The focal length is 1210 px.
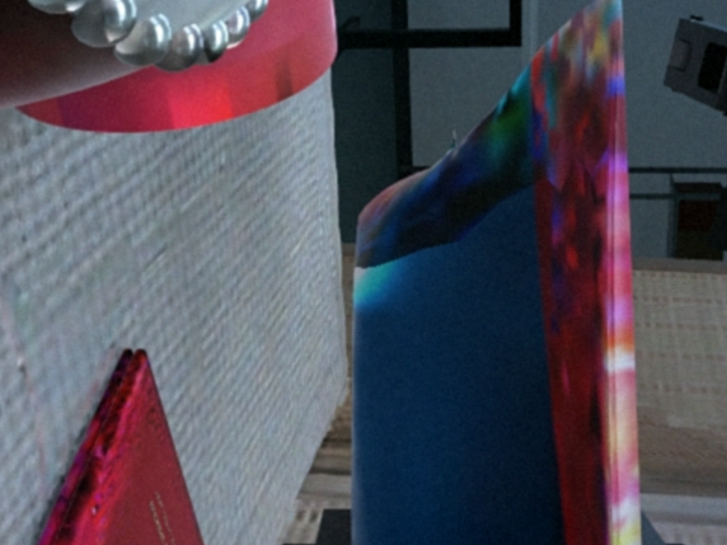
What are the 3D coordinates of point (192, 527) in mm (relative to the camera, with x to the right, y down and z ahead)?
(-75, 113, 536)

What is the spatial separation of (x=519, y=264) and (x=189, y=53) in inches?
3.40

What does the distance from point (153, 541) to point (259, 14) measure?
310mm

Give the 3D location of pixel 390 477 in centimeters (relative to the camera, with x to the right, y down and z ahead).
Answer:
(0.3, 2.1, 12.2)

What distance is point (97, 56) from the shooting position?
0.559 ft

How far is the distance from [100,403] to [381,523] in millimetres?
354

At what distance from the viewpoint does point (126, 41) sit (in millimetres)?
167

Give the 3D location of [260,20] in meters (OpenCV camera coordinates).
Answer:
(-0.029, -0.070, 0.339)

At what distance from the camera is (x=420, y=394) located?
11.9cm

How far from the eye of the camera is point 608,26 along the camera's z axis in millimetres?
98

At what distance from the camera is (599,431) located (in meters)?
0.10

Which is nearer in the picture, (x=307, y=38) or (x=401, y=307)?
(x=401, y=307)

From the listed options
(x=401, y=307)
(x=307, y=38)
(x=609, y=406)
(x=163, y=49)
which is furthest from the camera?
(x=307, y=38)

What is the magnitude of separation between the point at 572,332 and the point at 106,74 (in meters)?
0.10

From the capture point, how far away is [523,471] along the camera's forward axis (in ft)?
0.38

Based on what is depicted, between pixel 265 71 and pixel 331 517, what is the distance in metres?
0.21

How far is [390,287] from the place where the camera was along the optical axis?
0.12m

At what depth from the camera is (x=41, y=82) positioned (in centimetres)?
17.4

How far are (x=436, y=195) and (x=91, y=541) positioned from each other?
0.34 metres

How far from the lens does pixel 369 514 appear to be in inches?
4.89

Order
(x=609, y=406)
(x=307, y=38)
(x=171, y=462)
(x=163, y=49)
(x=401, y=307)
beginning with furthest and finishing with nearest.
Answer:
(x=171, y=462)
(x=307, y=38)
(x=163, y=49)
(x=401, y=307)
(x=609, y=406)

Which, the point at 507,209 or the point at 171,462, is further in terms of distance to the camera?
the point at 171,462

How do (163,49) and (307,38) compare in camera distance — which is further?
(307,38)
